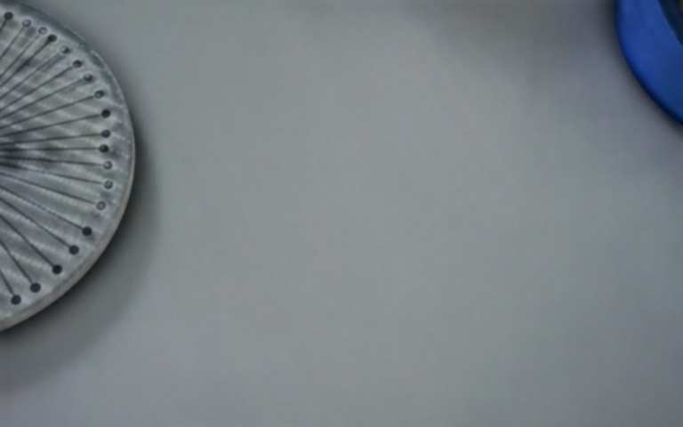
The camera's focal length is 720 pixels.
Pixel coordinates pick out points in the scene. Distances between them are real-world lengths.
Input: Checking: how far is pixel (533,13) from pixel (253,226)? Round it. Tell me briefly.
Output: The Euclidean distance from pixel (533,13) to pixel (253,226) measures 12 cm.
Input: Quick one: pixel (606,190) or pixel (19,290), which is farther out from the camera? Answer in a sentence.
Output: Of the two, pixel (19,290) and pixel (606,190), the farther is pixel (606,190).
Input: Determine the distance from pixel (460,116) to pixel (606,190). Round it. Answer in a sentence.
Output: Measured point to point, pixel (460,116) and pixel (606,190) are 5 cm apart.
